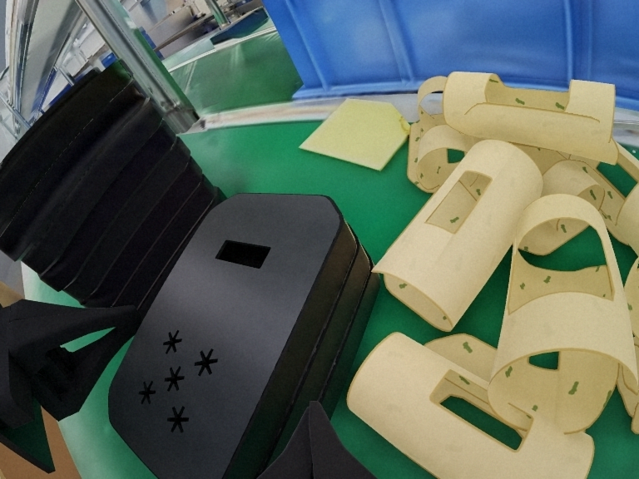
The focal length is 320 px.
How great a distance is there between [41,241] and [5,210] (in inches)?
1.20

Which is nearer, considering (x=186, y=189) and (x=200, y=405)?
(x=200, y=405)

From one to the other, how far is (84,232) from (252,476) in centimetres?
16.8

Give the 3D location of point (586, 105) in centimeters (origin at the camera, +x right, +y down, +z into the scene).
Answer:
(12.1, -6.1, 10.1)

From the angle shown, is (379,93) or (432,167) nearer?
(432,167)

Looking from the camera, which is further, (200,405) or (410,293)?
(410,293)

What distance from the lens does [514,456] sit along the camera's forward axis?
6.9cm

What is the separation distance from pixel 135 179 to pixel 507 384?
9.14 inches

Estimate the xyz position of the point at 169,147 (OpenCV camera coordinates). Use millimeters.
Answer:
(-108, -66, 207)

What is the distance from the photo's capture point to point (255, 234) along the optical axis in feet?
0.499

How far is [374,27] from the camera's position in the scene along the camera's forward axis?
250 millimetres

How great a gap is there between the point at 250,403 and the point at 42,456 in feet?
0.452

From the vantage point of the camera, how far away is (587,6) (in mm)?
130

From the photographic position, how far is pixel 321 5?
25.3cm

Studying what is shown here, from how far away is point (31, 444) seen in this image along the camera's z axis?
0.307 ft

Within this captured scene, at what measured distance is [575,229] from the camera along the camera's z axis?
139 mm

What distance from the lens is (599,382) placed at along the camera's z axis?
0.238 feet
